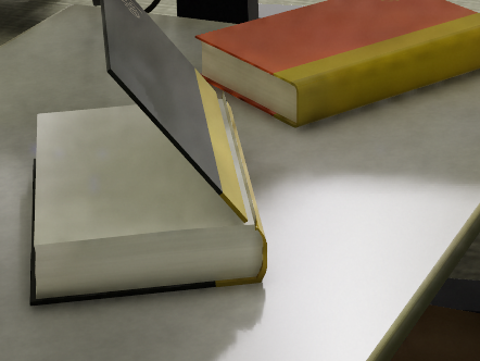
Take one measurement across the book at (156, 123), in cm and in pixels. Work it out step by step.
True span ≈ 15.5 cm
Opposite edges: (37, 135), (233, 116)
Span in pixels = √((233 − 37)² + (135 − 116)²) = 197 px
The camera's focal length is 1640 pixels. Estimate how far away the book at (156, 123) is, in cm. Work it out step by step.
Distance = focal length × true span ÷ span in pixels = 1640 × 15.5 ÷ 197 = 129.0 cm
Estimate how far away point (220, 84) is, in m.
1.51
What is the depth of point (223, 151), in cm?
123.0
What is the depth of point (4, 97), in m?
1.49
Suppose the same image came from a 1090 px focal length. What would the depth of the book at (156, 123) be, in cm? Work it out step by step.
Distance = focal length × true span ÷ span in pixels = 1090 × 15.5 ÷ 197 = 85.8 cm
